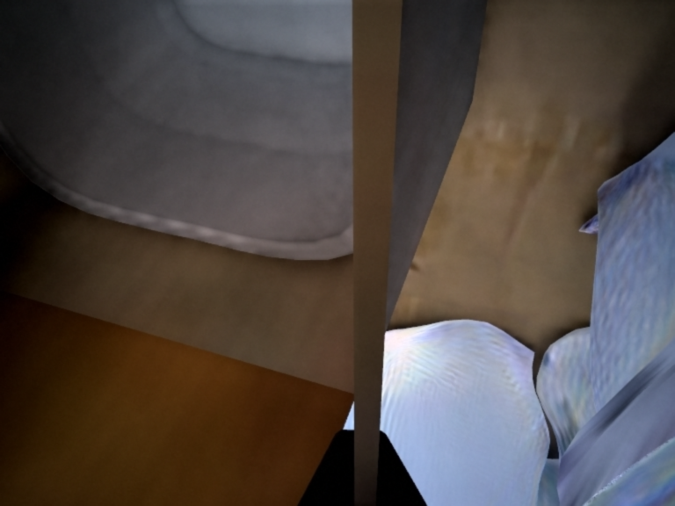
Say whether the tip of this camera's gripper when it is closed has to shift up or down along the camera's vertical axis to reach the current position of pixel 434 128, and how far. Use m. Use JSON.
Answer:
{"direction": "up", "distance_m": 0.081}

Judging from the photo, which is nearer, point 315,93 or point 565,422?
point 315,93

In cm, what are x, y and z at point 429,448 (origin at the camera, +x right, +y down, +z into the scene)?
(5.6, 11.9, 38.1)

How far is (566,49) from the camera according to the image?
0.313 meters

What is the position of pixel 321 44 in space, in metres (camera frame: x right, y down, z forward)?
(-0.008, -0.100, 0.299)

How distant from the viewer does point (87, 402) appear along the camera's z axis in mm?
203

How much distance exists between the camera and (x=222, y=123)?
0.955 feet

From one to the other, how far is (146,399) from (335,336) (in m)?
0.066

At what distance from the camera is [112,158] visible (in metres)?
0.277

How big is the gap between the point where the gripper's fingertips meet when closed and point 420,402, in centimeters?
29.7

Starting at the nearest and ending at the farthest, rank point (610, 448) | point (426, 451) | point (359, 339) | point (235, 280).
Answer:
point (359, 339) < point (610, 448) < point (235, 280) < point (426, 451)

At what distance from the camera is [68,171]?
267 mm

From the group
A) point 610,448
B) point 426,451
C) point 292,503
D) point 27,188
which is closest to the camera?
point 610,448

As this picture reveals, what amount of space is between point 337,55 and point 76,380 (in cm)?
18.7

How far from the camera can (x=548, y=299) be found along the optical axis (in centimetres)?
41.9

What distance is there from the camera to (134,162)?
27.8 cm

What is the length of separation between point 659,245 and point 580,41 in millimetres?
112

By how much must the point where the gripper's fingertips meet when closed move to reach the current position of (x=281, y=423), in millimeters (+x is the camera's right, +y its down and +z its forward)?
(-22, 17, 85)

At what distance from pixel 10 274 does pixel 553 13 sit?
27.1cm

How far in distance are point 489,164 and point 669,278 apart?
0.449 ft

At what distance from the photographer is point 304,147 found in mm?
277

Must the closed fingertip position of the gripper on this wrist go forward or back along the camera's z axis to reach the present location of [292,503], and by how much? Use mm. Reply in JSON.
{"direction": "forward", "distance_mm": 67}

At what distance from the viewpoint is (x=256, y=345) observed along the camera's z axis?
21.8 centimetres

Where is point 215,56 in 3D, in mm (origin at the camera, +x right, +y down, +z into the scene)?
(-61, -99, 316)

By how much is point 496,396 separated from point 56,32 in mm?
331

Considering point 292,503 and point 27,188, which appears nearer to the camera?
point 292,503

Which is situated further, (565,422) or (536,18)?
(565,422)
